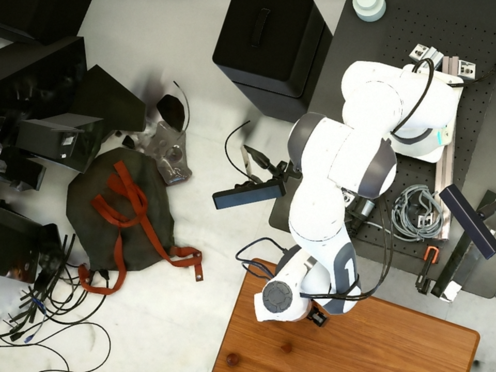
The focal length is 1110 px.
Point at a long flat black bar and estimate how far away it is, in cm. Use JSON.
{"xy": [455, 265], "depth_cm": 271.0}
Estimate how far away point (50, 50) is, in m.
3.58
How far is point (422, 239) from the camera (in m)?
2.74
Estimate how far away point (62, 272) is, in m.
3.65
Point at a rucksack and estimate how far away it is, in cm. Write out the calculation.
Position in the image: (103, 200)
Opposite edges: (116, 147), (141, 270)
Span in pixels = √((141 − 116)² + (270 − 147)²) = 126 px
Physical span ≈ 40.6 cm
Depth = focal length × physical span ÷ span in pixels = 1110 × 40.6 ÷ 126 = 357.7 cm
